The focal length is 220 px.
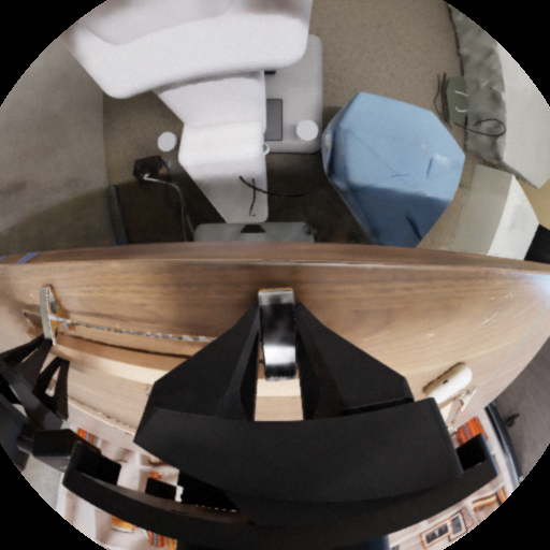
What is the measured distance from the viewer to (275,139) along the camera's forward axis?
0.624 metres

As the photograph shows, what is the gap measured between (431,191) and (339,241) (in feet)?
1.873

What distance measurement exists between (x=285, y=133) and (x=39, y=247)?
3.197 ft

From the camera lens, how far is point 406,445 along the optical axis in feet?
0.098

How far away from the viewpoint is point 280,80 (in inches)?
20.40

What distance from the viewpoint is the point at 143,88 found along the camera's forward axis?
20.3cm

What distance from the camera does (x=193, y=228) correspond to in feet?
3.261

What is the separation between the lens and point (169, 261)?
0.356 ft

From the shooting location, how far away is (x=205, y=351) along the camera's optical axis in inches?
2.43

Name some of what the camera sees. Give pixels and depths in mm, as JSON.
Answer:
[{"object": "wooden hanger", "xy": [141, 362], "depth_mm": 137}, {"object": "blue bin", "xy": [400, 206], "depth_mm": 507}, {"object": "white case", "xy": [464, 374], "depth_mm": 158}]

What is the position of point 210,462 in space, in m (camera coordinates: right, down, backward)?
(-0.013, 0.037, -0.031)

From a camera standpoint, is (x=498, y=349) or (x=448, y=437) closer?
(x=448, y=437)

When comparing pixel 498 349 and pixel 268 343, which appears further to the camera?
pixel 498 349

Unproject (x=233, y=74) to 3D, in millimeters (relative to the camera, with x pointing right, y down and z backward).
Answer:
(-63, -305, -237)

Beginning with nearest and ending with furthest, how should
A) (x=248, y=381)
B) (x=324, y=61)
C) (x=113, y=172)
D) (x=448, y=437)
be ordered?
(x=448, y=437) < (x=248, y=381) < (x=324, y=61) < (x=113, y=172)

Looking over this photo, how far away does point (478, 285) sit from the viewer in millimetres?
117

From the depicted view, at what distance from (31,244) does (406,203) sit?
3.995 feet

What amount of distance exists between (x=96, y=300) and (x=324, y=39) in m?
1.128
